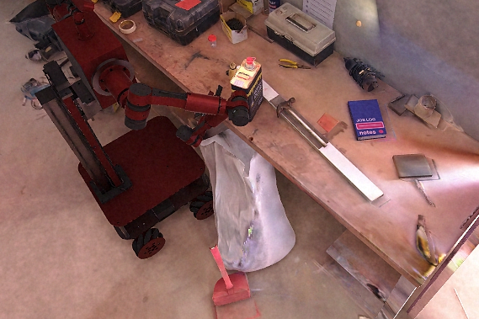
Measure the width of the blue record book at pixel x=363, y=119 from the image. [m]
That'd be about 0.15 m.
